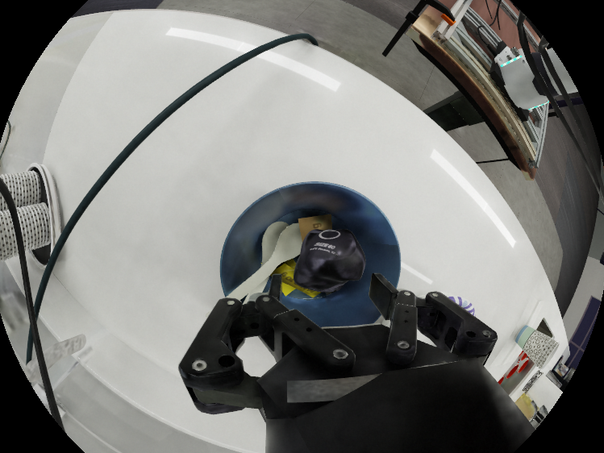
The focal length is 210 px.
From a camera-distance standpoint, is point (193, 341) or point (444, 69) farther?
point (444, 69)

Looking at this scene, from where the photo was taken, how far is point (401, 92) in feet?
3.303

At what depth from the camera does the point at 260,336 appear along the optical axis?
0.363 ft

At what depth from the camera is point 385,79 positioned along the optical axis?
989 millimetres

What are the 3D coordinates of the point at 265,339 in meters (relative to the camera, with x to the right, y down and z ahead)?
(-0.020, 0.063, 0.107)

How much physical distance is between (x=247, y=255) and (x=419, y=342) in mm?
185

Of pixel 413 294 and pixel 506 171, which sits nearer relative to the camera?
pixel 413 294

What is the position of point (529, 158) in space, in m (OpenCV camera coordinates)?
(0.705, -0.212, 0.368)

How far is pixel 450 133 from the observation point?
106.1cm

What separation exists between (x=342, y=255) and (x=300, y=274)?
50 mm

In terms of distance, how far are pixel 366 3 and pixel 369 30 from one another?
311 millimetres

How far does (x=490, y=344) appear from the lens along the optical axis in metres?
0.061

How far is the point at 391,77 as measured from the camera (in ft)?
3.239

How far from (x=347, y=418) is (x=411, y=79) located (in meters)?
1.511

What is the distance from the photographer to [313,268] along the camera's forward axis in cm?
19.9

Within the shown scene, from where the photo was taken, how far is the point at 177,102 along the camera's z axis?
138 millimetres

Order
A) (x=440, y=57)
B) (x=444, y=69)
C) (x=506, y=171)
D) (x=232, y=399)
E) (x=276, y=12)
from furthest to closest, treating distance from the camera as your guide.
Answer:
(x=506, y=171), (x=276, y=12), (x=444, y=69), (x=440, y=57), (x=232, y=399)
